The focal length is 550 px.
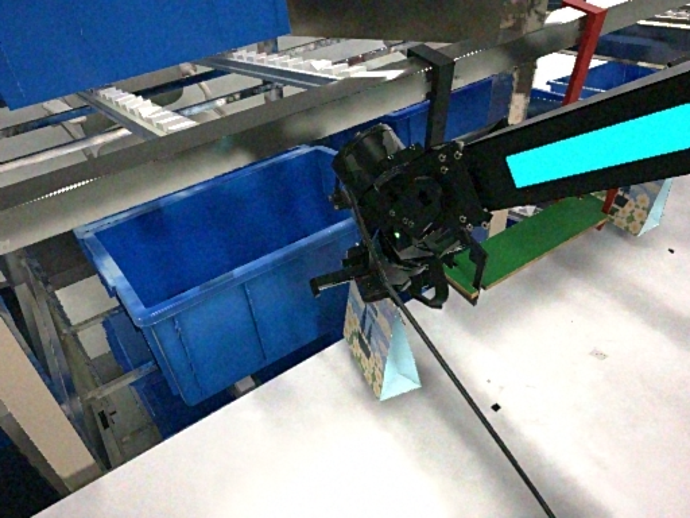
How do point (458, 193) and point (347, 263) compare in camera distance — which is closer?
point (458, 193)

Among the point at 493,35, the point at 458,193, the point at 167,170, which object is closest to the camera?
the point at 458,193

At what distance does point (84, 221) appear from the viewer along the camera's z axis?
47.0 cm

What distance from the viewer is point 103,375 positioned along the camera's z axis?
5.036ft

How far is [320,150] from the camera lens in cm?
110.3

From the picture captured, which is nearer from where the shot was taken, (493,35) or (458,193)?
(458,193)

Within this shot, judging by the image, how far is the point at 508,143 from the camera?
328mm

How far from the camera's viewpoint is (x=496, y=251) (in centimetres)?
77.3

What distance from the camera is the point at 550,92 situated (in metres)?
2.144

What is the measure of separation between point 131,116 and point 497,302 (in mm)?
555

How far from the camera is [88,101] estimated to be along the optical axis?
2.763 ft

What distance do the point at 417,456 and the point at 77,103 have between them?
5.414 ft

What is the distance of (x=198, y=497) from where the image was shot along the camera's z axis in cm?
61.2

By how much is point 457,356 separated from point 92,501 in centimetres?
47.2

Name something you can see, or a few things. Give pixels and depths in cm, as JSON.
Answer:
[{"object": "board", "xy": [550, 228], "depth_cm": 80.8}, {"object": "black flat bracket", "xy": [445, 76], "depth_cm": 61.3}, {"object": "flower gift bag", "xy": [369, 328], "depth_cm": 66.1}]

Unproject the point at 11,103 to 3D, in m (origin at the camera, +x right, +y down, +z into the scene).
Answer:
(-0.448, -0.209, 0.741)

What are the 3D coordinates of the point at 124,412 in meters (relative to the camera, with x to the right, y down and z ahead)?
(-0.637, 0.442, 1.594)

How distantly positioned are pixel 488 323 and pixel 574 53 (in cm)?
108.2
